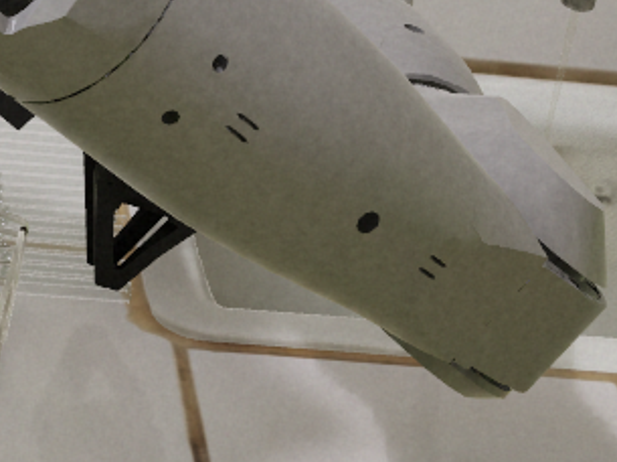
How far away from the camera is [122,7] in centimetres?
198.4

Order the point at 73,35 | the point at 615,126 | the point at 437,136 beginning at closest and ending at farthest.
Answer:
the point at 73,35 < the point at 437,136 < the point at 615,126

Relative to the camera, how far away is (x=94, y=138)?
6.683ft

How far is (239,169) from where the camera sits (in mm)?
2048

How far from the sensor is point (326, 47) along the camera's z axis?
205.9 centimetres

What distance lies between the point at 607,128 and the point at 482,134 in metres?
0.838

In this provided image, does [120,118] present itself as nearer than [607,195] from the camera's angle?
Yes

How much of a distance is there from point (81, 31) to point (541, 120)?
1.096 m

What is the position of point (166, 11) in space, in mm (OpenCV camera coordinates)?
(-57, -88, 1997)

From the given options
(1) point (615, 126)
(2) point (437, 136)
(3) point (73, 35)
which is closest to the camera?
(3) point (73, 35)

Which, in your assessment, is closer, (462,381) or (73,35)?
(73,35)

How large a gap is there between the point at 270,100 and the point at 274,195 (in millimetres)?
47

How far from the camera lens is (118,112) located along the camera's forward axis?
201.7 centimetres

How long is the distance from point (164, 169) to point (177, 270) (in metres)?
0.739

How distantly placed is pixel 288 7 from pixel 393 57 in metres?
0.302

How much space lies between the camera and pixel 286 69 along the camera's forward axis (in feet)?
6.692

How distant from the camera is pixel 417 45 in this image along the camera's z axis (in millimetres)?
2359

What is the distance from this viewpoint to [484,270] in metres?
2.153

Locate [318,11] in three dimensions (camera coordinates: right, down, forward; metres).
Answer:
(0.004, -0.091, 2.065)

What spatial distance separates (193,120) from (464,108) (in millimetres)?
270

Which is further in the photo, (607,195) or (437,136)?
(607,195)

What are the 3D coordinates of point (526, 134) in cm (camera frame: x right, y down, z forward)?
(9.9, -4.3, 225.1)

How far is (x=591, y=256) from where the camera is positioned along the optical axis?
221.8 cm
